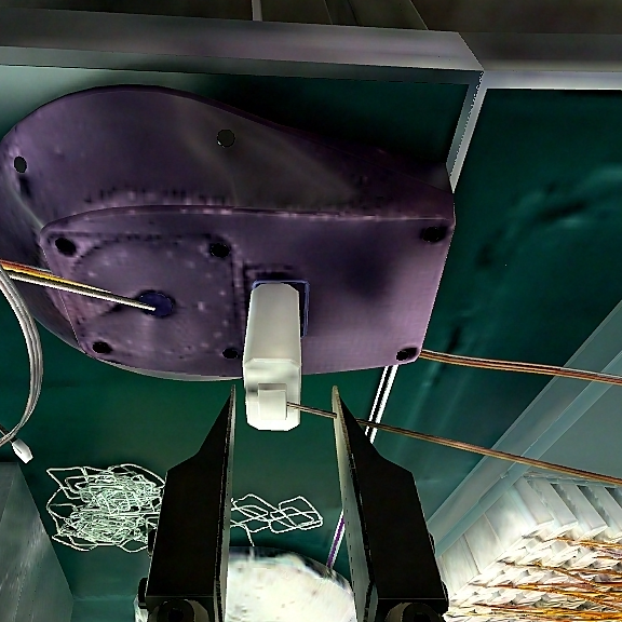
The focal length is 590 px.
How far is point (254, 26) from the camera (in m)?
0.16
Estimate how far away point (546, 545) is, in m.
0.29
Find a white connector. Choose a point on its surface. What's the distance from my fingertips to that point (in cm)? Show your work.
Where the fingertips would meet: pixel (283, 392), depth ≈ 14.9 cm
White connector: pixel (267, 394), depth ≈ 14.3 cm
Forward = object depth - fingertip depth = 14.3 - 14.9 = -0.6 cm
Right of the fingertips ≈ -0.4 cm
Down from the fingertips ≈ 0.0 cm
Straight-line distance = sqrt(forward^2 + right^2 + down^2) = sqrt((-0.6)^2 + (-0.4)^2 + 0.0^2) = 0.7 cm
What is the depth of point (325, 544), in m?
0.35
